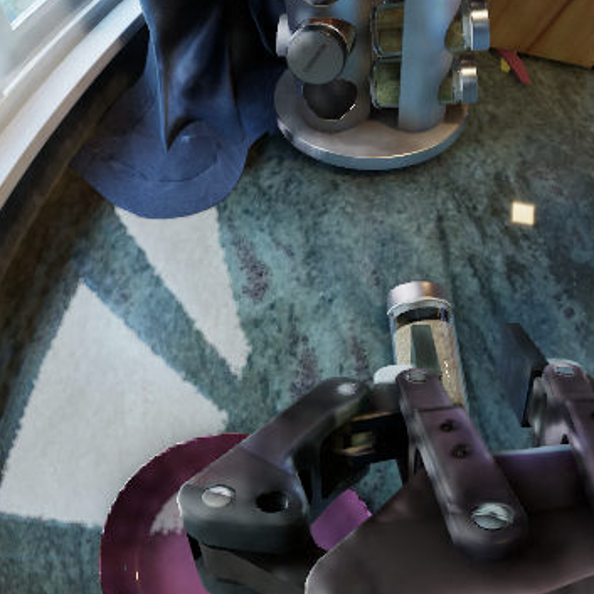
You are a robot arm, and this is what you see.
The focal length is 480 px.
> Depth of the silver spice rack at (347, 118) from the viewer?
39.1 cm from the camera.
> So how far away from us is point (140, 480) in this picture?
Its depth is about 29.4 cm.
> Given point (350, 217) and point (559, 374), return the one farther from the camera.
It's point (350, 217).
